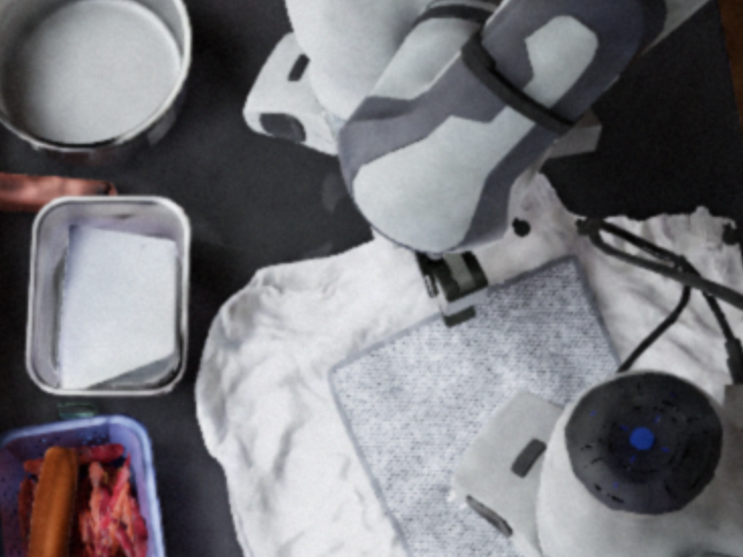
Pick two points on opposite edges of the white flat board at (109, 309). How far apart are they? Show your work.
True size ≈ 7.2 cm
Opposite edges: (63, 306), (176, 315)
Size in pixels = √((176 - 63)² + (315 - 306)²) = 113 px
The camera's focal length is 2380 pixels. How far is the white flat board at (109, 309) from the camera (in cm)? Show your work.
Depth = focal length × true size / size in pixels = 2380 × 7.2 / 113 = 151.6 cm
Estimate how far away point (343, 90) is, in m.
1.310
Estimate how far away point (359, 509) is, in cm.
152.1
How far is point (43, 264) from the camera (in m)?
1.520
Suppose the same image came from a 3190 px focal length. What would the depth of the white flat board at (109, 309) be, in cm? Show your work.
Depth = focal length × true size / size in pixels = 3190 × 7.2 / 113 = 203.3 cm
